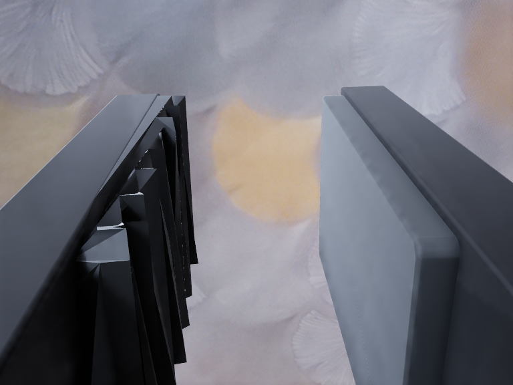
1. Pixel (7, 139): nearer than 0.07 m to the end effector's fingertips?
No
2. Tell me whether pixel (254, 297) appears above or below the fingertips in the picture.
Below
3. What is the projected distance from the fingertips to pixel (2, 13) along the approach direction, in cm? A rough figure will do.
11
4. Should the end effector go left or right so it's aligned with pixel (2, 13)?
left
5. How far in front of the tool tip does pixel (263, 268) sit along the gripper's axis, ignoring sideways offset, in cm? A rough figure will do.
13
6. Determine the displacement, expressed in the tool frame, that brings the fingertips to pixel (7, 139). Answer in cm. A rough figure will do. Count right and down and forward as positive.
-9, 3, 11
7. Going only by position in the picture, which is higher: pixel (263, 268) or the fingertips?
The fingertips
